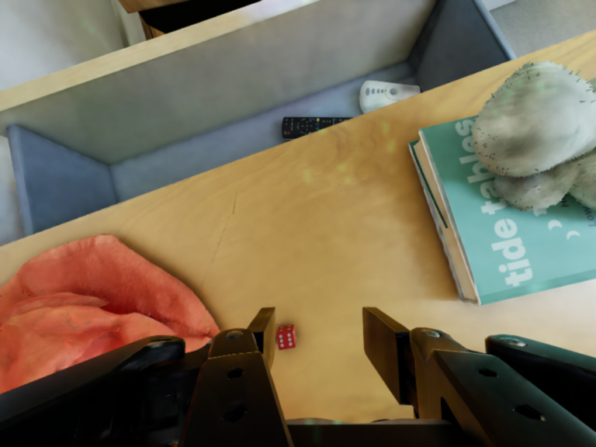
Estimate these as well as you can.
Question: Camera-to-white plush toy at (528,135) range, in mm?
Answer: 128

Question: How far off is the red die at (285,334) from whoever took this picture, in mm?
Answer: 182

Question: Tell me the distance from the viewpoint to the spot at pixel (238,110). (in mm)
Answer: 452

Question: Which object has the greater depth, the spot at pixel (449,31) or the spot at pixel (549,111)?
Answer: spot at pixel (449,31)

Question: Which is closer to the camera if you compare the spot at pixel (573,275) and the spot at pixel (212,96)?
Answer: spot at pixel (573,275)

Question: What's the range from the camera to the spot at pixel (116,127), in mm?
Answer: 390

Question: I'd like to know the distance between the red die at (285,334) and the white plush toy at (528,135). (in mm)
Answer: 219

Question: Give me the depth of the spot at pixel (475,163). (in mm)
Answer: 182

